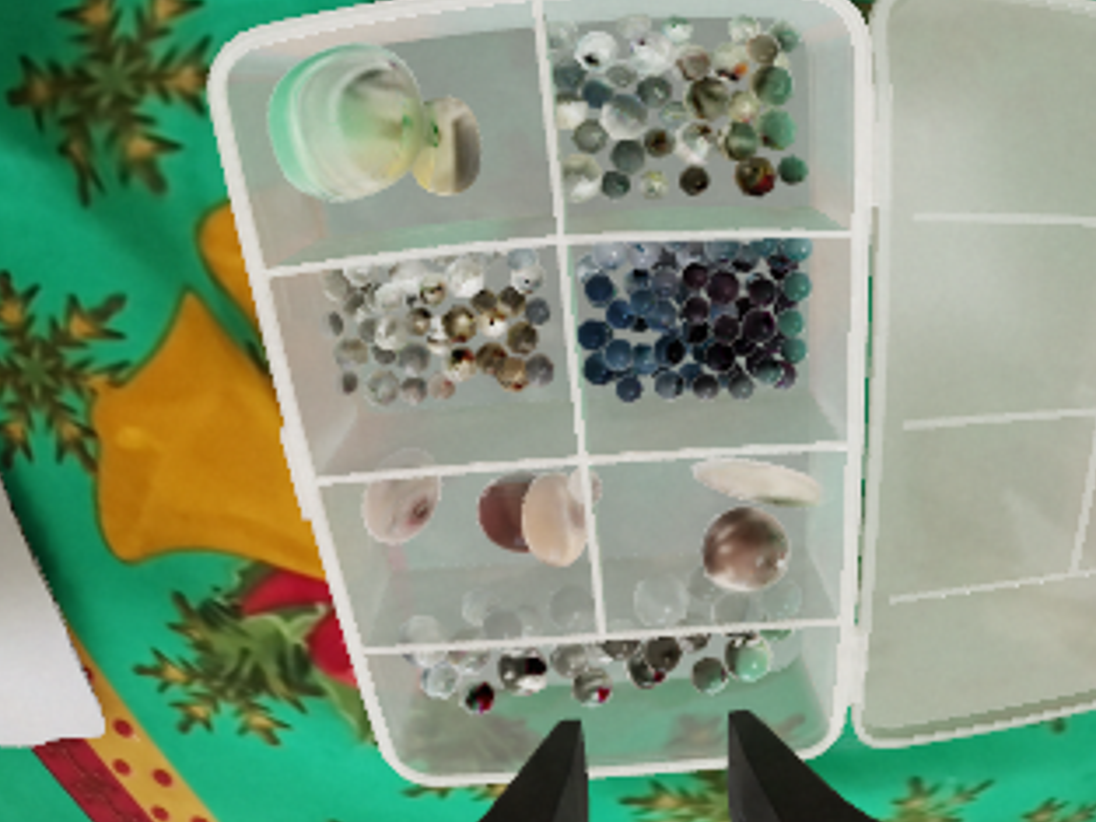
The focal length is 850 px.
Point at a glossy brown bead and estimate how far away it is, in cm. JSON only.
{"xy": [744, 557], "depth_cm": 14.9}
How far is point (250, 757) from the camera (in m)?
0.193
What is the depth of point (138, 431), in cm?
14.8
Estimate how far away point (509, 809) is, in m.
0.081
